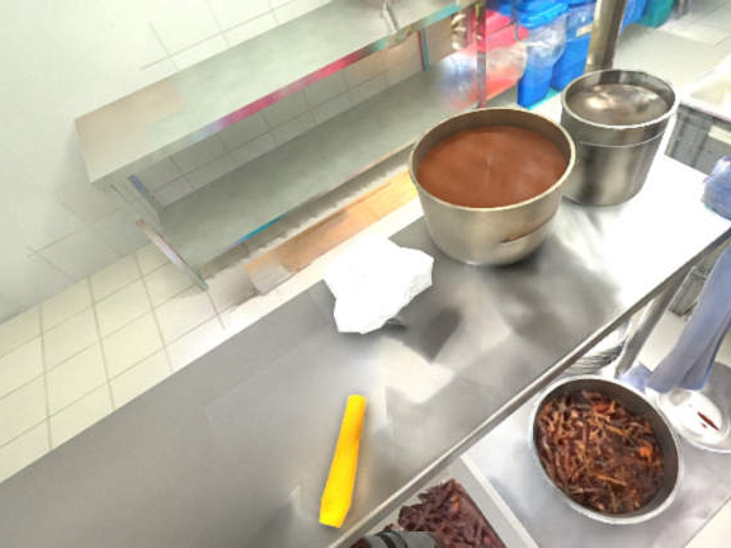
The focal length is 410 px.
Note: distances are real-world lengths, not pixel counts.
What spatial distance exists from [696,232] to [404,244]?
333 millimetres

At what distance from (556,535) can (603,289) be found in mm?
506

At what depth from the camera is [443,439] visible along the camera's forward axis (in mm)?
372

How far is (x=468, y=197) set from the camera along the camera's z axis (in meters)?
0.43

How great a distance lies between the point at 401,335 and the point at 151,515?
0.29 m

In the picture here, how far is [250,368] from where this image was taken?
1.542 ft

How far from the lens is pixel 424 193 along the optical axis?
0.42m

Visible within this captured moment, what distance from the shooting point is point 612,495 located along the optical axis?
64.7cm

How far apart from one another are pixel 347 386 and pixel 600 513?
0.53m

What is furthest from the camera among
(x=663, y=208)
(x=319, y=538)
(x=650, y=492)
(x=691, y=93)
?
(x=691, y=93)

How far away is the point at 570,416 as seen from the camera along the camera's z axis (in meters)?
0.73

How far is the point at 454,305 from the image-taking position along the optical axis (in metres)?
0.45

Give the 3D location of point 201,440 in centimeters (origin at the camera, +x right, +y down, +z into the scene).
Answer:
(-16.4, 16.9, 43.3)

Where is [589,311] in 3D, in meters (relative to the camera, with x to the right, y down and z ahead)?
(0.233, 0.039, 0.409)

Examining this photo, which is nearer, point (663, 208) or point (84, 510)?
point (84, 510)

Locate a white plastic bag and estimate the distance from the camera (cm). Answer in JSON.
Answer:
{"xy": [372, 298], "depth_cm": 43.6}

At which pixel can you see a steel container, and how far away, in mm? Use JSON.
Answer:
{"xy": [617, 159], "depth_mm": 426}

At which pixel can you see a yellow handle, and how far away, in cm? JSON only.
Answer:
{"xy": [342, 500], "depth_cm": 34.4}

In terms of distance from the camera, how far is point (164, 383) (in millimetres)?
486

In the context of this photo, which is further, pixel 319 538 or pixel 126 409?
pixel 126 409
